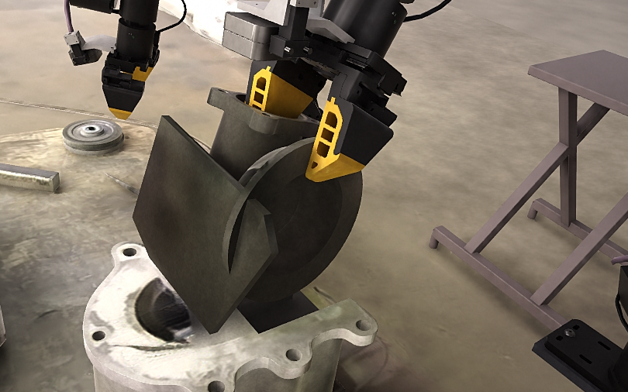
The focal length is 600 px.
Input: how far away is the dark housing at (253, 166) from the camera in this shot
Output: Approximately 44.6 centimeters
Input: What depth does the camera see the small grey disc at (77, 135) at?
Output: Approximately 99.6 centimeters
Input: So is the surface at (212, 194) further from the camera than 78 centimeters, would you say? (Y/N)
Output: N
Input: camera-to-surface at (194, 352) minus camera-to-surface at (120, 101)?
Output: Approximately -43.4 centimeters
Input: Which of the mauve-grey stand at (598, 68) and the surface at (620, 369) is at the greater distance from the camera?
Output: The mauve-grey stand at (598, 68)
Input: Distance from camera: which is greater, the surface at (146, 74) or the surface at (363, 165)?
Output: The surface at (146, 74)
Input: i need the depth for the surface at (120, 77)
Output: Approximately 89.3 centimeters
